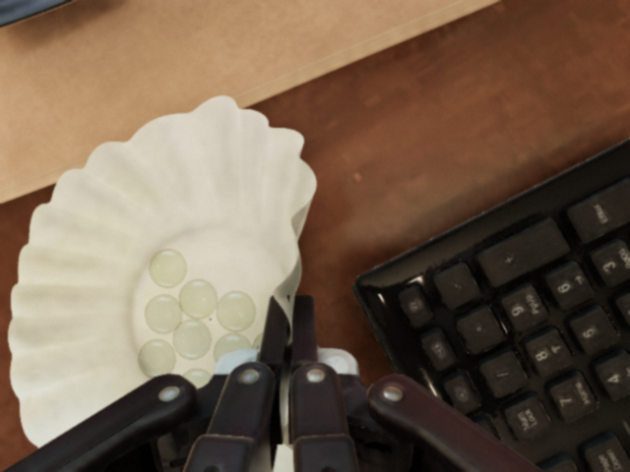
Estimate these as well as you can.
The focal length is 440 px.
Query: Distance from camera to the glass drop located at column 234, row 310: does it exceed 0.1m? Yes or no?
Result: yes
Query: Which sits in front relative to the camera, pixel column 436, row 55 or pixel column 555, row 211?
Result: pixel column 555, row 211
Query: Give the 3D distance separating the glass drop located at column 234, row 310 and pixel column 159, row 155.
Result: 0.071m
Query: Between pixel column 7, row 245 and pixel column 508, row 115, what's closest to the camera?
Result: pixel column 508, row 115
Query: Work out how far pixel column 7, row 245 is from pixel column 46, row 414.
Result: 0.109m
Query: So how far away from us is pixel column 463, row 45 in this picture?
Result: 0.197m
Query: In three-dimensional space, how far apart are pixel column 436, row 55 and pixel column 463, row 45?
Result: 0.012m
